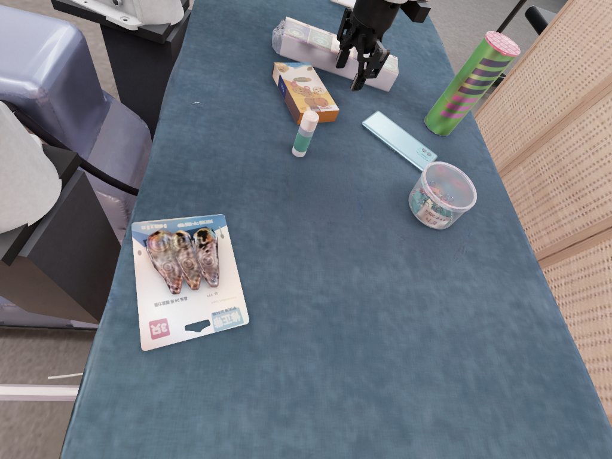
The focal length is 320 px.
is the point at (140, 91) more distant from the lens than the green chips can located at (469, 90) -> yes
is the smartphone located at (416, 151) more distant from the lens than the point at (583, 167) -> no
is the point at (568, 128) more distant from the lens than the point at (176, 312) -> yes
